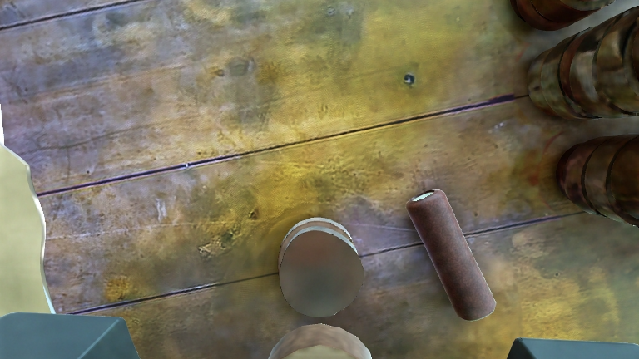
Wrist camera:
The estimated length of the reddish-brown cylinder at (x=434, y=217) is 10.8 cm.
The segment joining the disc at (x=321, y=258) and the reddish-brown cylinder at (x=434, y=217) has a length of 9.2 cm.
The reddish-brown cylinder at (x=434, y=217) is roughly 3.1 cm across.
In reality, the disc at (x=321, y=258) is 6.3 cm wide.
